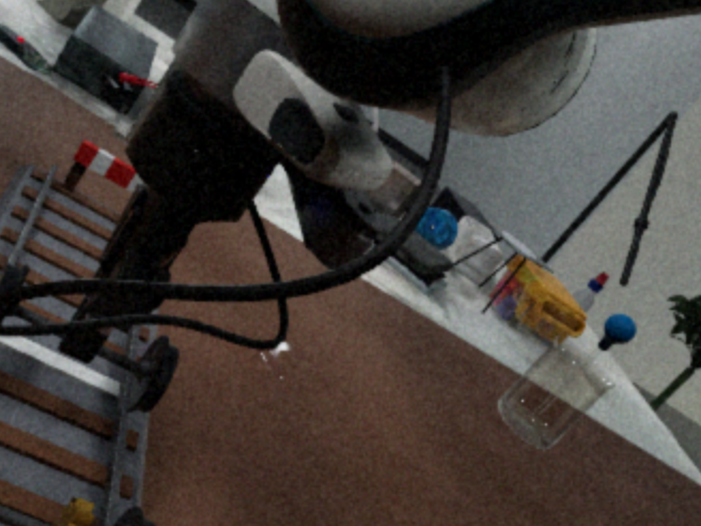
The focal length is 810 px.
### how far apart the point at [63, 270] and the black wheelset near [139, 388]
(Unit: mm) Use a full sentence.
As the crow flies, the point at [63, 270] to the black wheelset near [139, 388] is 199mm.

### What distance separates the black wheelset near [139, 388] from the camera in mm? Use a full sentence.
Seen from the camera, the black wheelset near [139, 388] lies at a depth of 495mm.

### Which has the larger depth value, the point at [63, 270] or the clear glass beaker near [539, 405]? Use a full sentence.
Of the point at [63, 270] and the clear glass beaker near [539, 405], the more distant from the viewpoint is the clear glass beaker near [539, 405].

